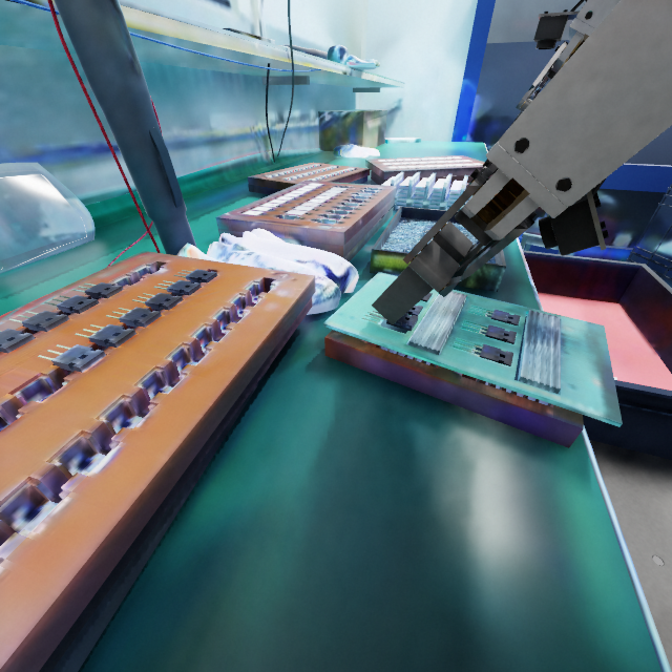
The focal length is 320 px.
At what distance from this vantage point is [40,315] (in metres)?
0.218

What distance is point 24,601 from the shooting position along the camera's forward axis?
0.096 m

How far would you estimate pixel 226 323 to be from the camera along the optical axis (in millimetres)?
242

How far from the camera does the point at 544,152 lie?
4.86 inches

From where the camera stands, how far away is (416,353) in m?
0.228

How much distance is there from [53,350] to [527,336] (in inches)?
12.71

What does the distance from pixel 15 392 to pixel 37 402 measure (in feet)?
0.068

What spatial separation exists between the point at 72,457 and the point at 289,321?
0.481 feet

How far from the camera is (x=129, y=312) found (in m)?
0.223

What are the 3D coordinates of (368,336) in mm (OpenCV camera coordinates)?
(25, 0, 244)

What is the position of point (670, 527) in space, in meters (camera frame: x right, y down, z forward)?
(0.487, 0.279, 0.459)

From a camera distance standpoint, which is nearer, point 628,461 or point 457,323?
point 457,323

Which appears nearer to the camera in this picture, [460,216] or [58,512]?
[58,512]

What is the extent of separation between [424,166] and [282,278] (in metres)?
0.659

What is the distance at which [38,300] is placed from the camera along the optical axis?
240 millimetres

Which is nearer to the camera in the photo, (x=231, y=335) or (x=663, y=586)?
(x=231, y=335)

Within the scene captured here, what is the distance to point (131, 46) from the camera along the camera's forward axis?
0.260 m

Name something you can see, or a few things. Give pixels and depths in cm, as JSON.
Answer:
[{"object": "heat sink", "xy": [536, 336], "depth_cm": 24.1}, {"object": "transistor", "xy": [107, 338], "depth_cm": 19.8}, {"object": "brown pad tray", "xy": [324, 228], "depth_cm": 38.7}, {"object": "green board", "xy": [585, 373], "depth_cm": 21.2}]
